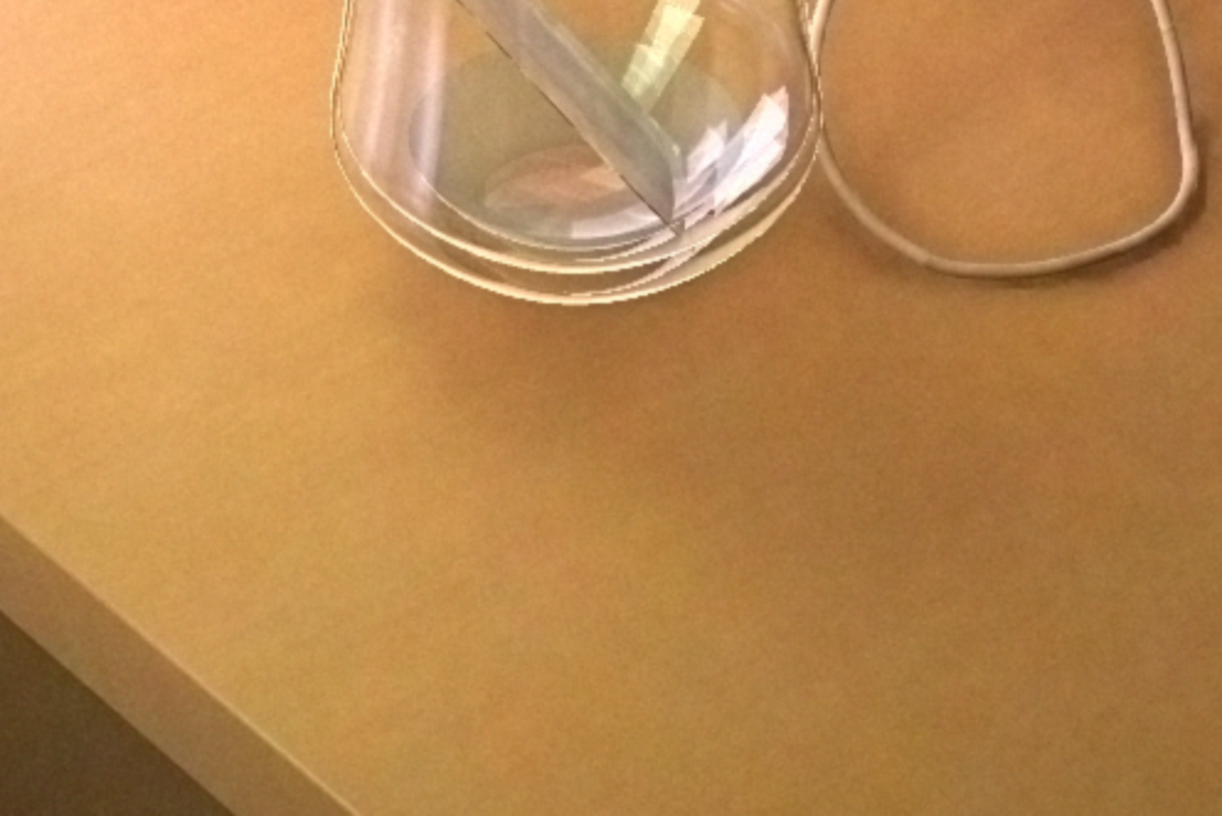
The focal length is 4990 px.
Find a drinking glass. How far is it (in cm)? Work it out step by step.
Location: (636, 129)
Edges: (343, 19), (807, 19)
Apparent span = 807 - 343 = 464 px
True span: about 9.0 cm
Depth = focal length * true span / apparent span = 4990 * 9.0 / 464 = 96.8 cm
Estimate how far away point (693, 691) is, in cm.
90.3
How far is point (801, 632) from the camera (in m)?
0.92
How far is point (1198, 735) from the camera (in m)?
0.89
